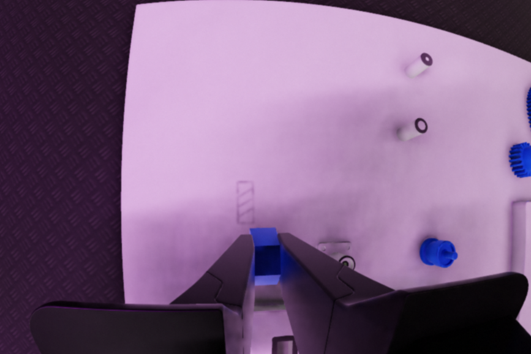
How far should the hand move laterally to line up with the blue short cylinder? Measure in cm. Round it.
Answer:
right 10 centimetres
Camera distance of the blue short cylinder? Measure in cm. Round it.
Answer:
14 centimetres
